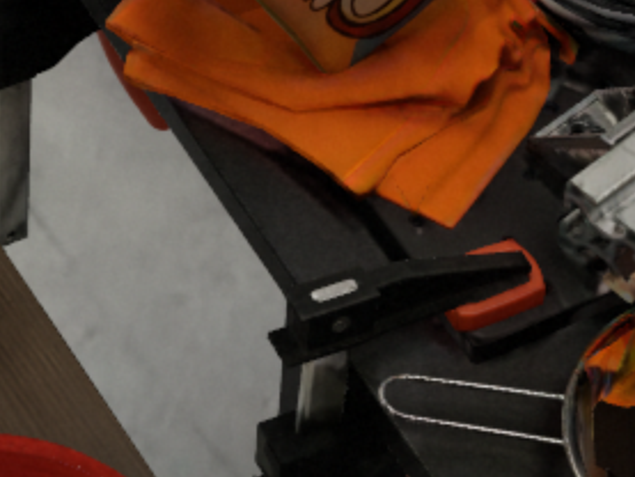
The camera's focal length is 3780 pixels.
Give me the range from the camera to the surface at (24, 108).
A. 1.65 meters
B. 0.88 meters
A. 1.65 meters
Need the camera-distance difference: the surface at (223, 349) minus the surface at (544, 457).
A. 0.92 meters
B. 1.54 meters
A. 0.92 meters
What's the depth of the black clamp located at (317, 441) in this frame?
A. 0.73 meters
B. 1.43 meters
B. 1.43 meters
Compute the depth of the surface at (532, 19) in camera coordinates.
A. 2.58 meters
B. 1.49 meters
B. 1.49 meters
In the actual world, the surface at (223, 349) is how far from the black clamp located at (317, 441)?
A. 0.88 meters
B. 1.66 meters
A. 0.88 meters
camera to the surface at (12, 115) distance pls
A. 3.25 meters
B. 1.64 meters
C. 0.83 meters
B. 1.64 meters
